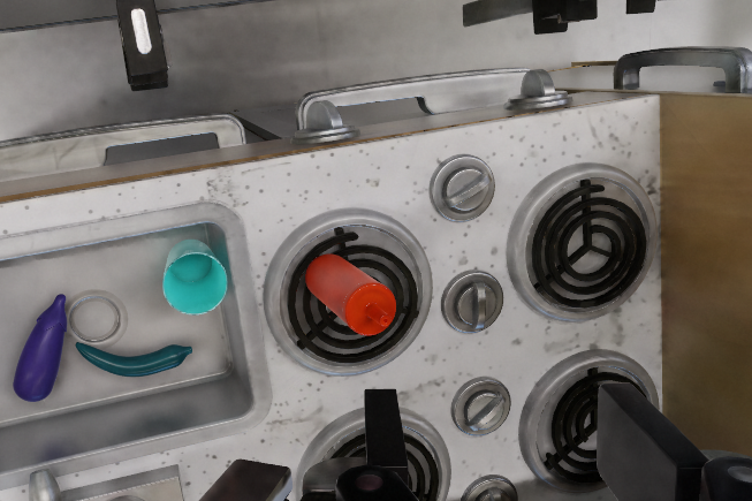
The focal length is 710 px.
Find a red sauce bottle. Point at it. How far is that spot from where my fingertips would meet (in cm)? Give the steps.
Where the fingertips would meet: at (493, 413), depth: about 16.2 cm
Red sauce bottle: at (354, 308), depth: about 44.1 cm
Forward = object depth - fingertip depth = 44.1 - 16.2 = 27.9 cm
Right of the fingertips: about -1.9 cm
Down from the fingertips: about 0.5 cm
Distance = sqrt(forward^2 + right^2 + down^2) = sqrt(27.9^2 + (-1.9)^2 + 0.5^2) = 28.0 cm
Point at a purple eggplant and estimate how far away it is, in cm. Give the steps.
Location: (40, 372)
Edge pixels: (27, 400), (62, 293)
Size in the image = sqrt((62 - 27)^2 + (400 - 293)^2) = 113 px
True size: about 8.8 cm
Distance = focal length * true size / size in the image = 710 * 8.8 / 113 = 55.3 cm
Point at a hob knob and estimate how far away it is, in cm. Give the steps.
Location: (472, 308)
Edge pixels: (462, 321), (489, 286)
Size in the image = sqrt((489 - 462)^2 + (321 - 286)^2) = 44 px
True size: about 3.5 cm
Distance = focal length * true size / size in the image = 710 * 3.5 / 44 = 56.5 cm
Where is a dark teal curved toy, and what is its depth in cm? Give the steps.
Location: (122, 363)
Edge pixels: (85, 358), (183, 361)
Size in the image = sqrt((183 - 85)^2 + (361 - 358)^2) = 98 px
True size: about 7.8 cm
Distance = focal length * true size / size in the image = 710 * 7.8 / 98 = 56.5 cm
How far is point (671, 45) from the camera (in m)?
1.20
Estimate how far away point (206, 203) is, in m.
0.51
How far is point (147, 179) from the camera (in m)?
0.50
